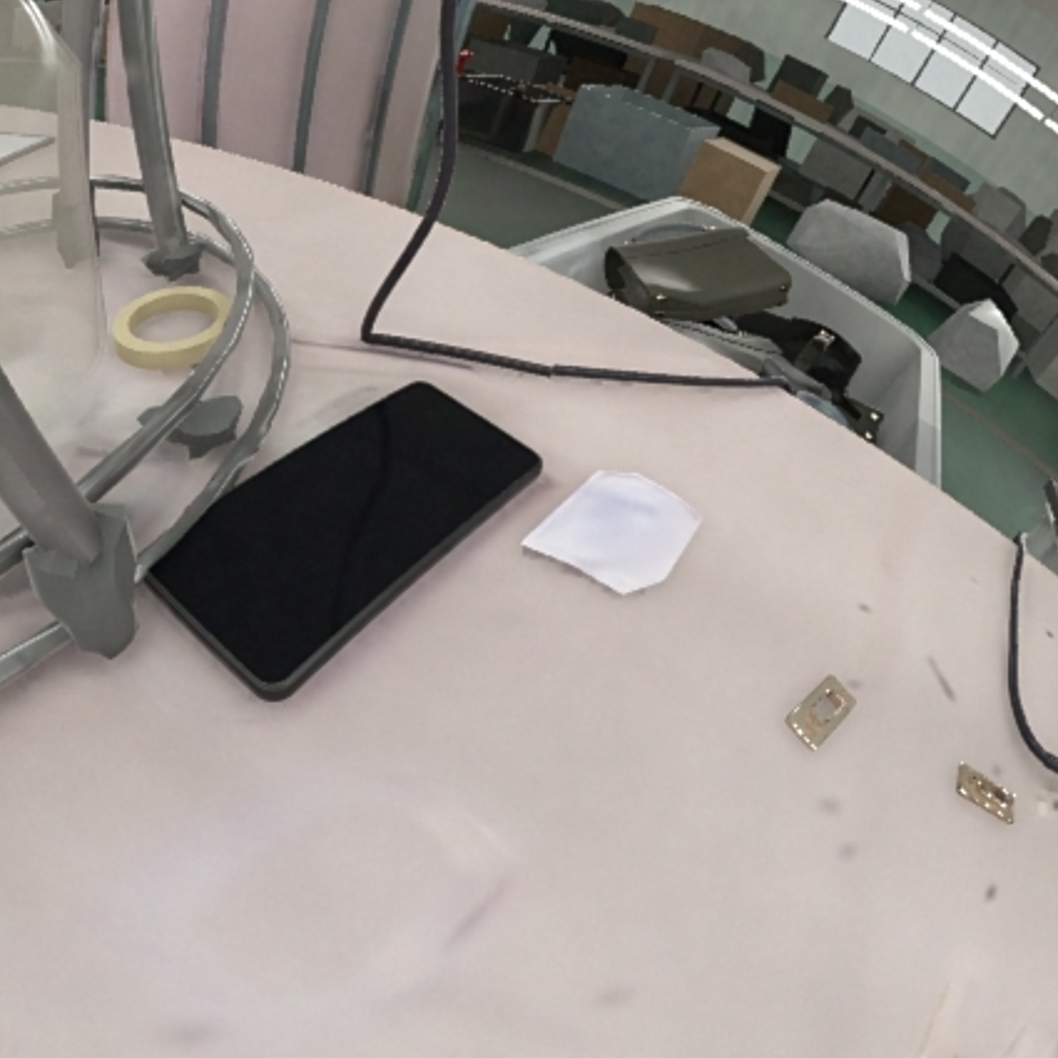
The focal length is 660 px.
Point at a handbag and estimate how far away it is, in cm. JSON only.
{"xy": [680, 275], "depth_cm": 87.8}
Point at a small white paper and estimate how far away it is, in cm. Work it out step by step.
Pixel: (603, 536)
Edges: (565, 500), (676, 561)
Apparent size = sqrt((676 - 565)^2 + (561 - 500)^2) = 127 px
Physical size ≈ 5.3 cm
Distance from the camera = focal length * physical size / apparent size = 660 * 5.3 / 127 = 27.5 cm
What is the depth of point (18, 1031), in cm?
9.4
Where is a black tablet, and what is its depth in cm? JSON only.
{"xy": [404, 459], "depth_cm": 24.8}
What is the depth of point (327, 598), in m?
0.199
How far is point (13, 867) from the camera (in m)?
0.118
